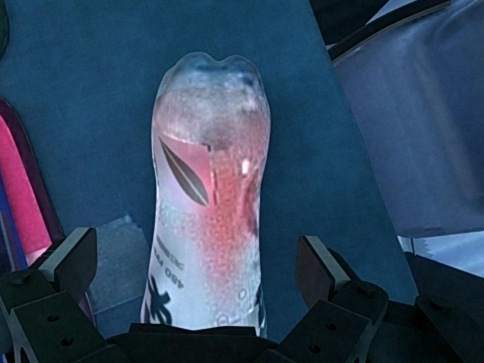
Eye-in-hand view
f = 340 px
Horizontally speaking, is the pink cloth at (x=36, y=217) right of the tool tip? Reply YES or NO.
NO
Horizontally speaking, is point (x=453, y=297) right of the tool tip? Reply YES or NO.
YES
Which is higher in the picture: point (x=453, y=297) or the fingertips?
the fingertips
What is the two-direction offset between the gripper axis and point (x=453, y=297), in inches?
right by 10.7in / down by 5.9in
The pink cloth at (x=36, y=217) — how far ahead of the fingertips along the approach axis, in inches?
2.8in
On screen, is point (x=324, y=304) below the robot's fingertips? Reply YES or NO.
YES
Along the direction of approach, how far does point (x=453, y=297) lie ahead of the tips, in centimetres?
18.4cm
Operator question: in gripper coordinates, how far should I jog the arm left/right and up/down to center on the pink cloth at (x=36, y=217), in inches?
left by 4.2in / down by 0.5in
